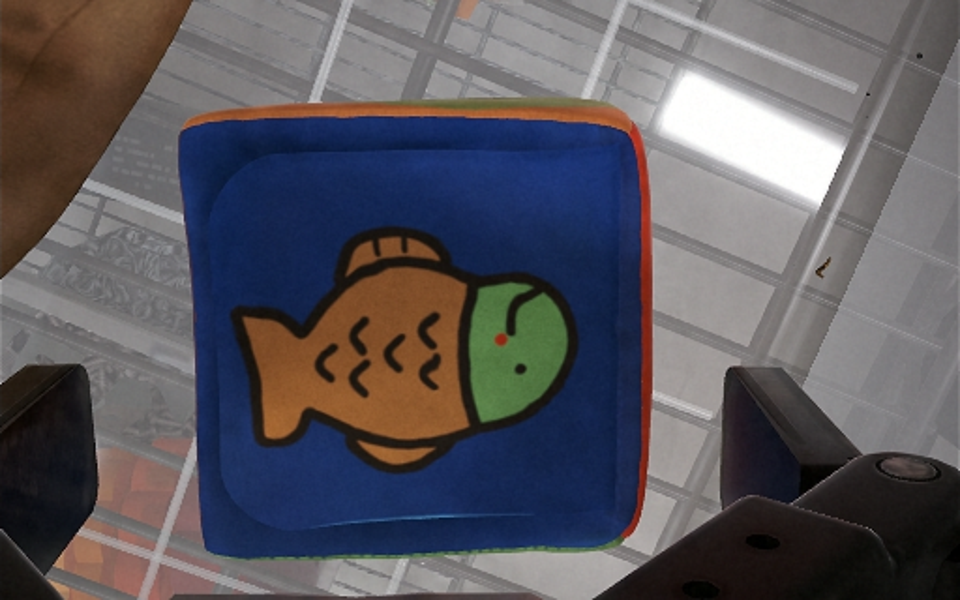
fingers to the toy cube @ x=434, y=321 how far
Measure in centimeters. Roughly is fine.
Around 2cm to the toy cube @ x=434, y=321.
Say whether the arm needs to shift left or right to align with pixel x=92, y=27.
Left!
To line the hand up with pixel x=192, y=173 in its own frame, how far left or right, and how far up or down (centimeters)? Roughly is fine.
It's 4cm left and 3cm up.
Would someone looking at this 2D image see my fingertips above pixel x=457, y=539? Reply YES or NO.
YES.
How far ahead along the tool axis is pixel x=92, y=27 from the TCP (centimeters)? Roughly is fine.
I'd say 6cm.
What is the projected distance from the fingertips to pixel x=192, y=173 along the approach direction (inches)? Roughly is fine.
1in or so.
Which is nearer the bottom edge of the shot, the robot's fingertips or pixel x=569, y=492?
Pixel x=569, y=492 is closer to the bottom edge than the robot's fingertips.
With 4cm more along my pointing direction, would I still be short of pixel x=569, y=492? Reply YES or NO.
NO
